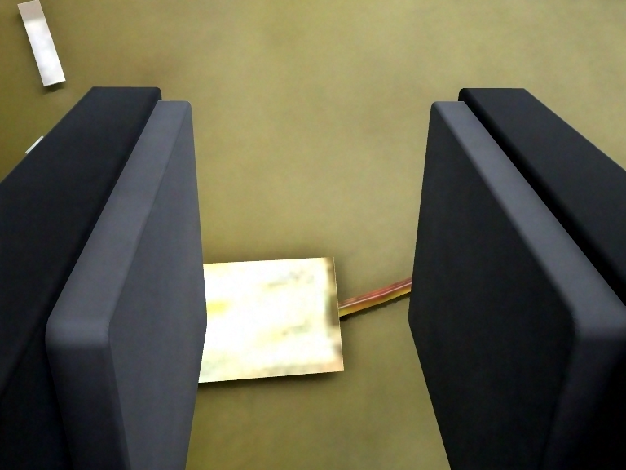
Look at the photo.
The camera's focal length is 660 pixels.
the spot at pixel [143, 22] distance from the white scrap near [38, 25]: 22 millimeters
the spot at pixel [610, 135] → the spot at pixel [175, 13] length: 104 millimeters
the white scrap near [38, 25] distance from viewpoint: 139 millimeters
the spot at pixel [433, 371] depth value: 64 millimeters
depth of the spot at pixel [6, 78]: 137 millimeters
